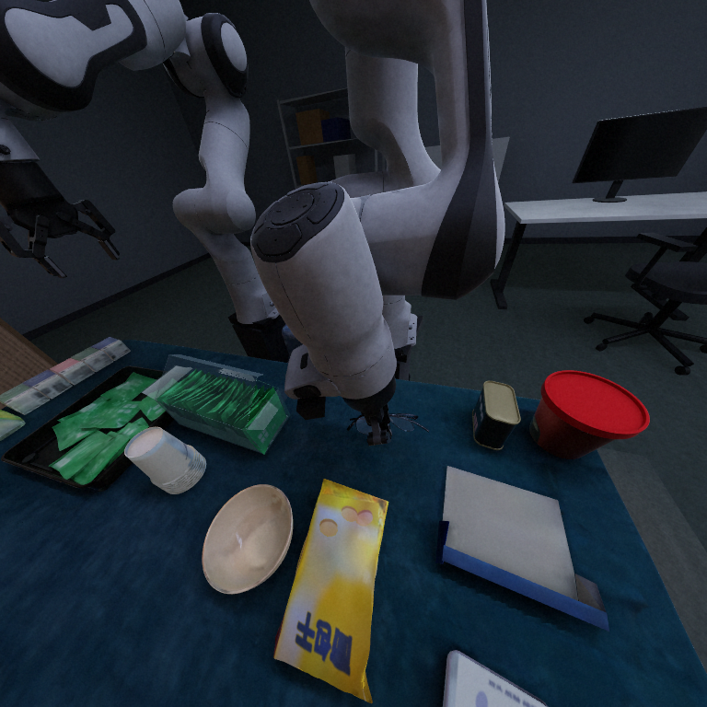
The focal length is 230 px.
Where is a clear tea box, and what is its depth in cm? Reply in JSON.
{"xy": [226, 399], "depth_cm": 41.2}
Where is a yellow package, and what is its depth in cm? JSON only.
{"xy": [351, 540], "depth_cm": 29.1}
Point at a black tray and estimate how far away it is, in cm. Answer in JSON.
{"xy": [30, 454], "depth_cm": 49.5}
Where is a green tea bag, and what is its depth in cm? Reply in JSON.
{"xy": [121, 393], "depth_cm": 60.5}
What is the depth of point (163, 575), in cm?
33.0
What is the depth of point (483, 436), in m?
0.413
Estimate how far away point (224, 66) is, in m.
0.521
